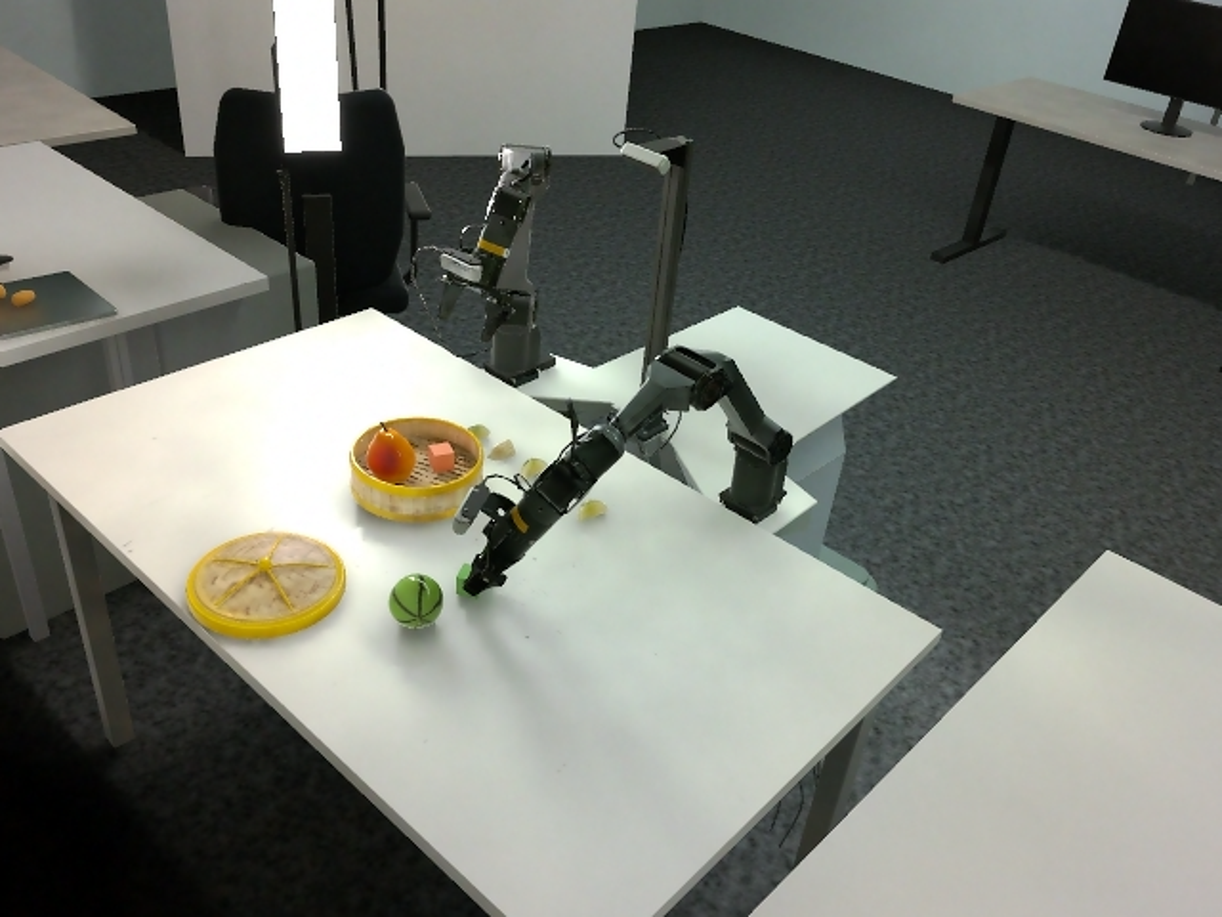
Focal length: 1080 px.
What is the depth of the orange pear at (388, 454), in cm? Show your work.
Physical size ≈ 8.1 cm
Edge pixels: (368, 445), (414, 467)
Size in pixels = √((414 − 368)² + (467 − 445)²) = 51 px
Depth = focal length × physical size ÷ size in pixels = 1080 × 8.1 ÷ 51 = 171.5 cm
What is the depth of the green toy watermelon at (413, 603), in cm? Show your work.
Physical size ≈ 7.3 cm
Edge pixels: (397, 620), (435, 582)
Size in pixels = √((435 − 397)² + (620 − 582)²) = 54 px
Depth = focal length × physical size ÷ size in pixels = 1080 × 7.3 ÷ 54 = 146.0 cm
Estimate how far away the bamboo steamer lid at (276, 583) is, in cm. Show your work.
Physical size ≈ 21.7 cm
Edge pixels: (187, 594), (345, 576)
Size in pixels = √((345 − 187)² + (594 − 576)²) = 159 px
Depth = focal length × physical size ÷ size in pixels = 1080 × 21.7 ÷ 159 = 147.4 cm
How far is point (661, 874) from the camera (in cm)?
122.9
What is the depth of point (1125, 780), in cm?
141.6
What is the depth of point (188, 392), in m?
1.996
